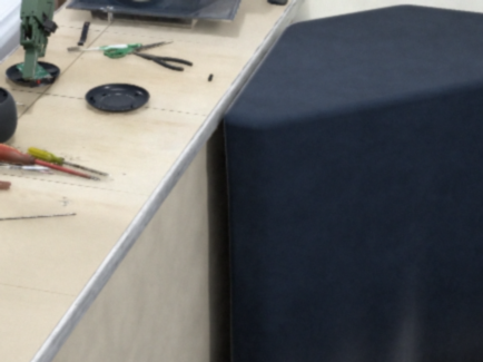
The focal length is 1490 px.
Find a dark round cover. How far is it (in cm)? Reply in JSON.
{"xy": [122, 99], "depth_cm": 346.6}
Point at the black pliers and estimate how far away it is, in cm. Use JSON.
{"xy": [158, 61], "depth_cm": 365.8}
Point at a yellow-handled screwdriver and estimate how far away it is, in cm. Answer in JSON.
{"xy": [61, 160], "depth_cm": 316.2}
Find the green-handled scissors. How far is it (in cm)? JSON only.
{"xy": [124, 50], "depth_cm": 371.2}
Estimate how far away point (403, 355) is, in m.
3.976
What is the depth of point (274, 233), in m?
3.563
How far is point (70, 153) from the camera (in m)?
3.228
